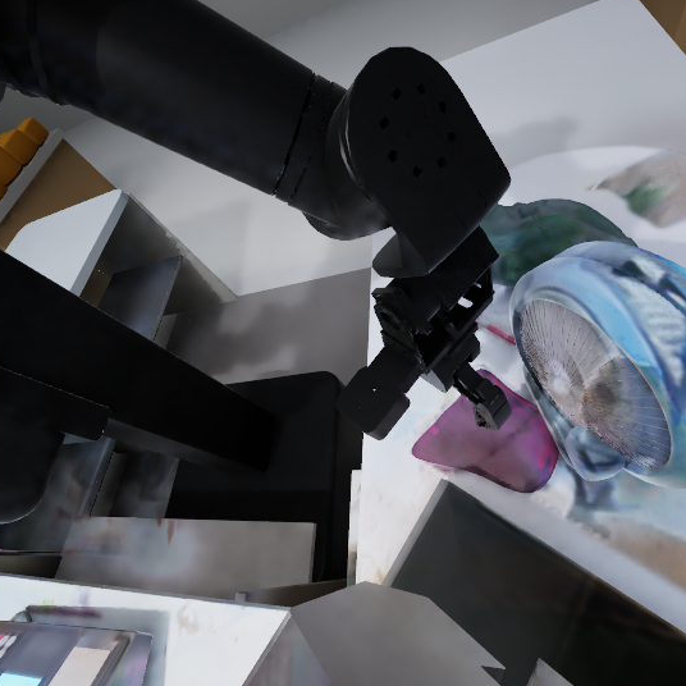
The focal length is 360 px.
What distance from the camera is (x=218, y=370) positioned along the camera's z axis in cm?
179.9

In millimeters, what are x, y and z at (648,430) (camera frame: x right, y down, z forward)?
(259, 74, 298)

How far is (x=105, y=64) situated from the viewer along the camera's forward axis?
0.574ft

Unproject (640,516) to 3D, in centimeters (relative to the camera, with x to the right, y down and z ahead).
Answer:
(32.9, 19.2, 38.7)

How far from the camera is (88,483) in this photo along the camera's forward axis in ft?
4.02

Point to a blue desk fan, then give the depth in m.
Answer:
(612,392), 0.308 m

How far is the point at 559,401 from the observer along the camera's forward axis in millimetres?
371

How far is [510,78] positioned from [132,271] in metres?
1.75

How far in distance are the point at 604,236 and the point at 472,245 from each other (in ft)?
1.10

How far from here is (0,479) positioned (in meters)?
0.49

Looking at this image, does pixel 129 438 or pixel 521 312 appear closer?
pixel 521 312

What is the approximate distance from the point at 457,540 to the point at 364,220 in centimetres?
35.9

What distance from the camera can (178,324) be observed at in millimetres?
2101

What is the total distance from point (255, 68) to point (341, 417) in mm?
990

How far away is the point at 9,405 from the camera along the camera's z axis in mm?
509

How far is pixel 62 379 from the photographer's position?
0.59 meters

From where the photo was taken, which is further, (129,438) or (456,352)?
(129,438)

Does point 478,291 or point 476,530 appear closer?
point 478,291
